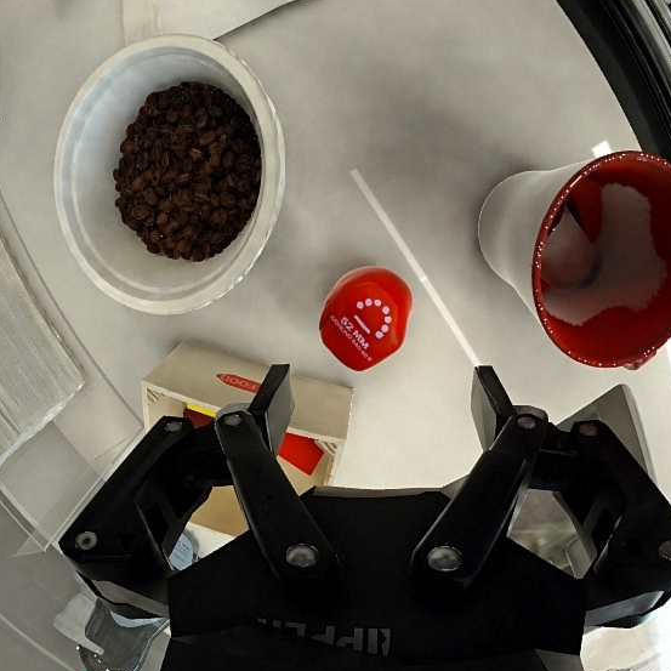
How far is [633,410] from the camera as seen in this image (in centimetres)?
27.1

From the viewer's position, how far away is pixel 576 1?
173 millimetres

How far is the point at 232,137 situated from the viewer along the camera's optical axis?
0.20 m

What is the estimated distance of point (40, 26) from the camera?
0.19 meters

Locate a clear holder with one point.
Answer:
[73,455]

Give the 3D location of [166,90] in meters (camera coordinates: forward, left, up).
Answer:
(0.186, 0.107, 0.141)

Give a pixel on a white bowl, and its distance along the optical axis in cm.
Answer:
[98,130], 19.0 cm

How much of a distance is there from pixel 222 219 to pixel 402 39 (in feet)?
0.50

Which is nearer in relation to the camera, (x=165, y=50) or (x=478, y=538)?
(x=478, y=538)

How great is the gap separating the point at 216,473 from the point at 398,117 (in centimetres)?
20.7

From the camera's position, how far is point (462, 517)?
0.230 ft

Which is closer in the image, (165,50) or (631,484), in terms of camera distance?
(631,484)

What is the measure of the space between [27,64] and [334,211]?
0.32 m

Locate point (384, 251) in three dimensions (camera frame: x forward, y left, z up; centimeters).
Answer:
(23.6, -3.0, 5.2)

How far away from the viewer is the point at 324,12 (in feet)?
0.59

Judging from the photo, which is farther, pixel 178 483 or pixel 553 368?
pixel 553 368

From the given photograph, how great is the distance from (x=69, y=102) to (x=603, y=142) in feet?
1.30

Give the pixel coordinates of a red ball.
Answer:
(360, 303)

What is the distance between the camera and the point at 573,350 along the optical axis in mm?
132

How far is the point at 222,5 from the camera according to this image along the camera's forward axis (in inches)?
7.02
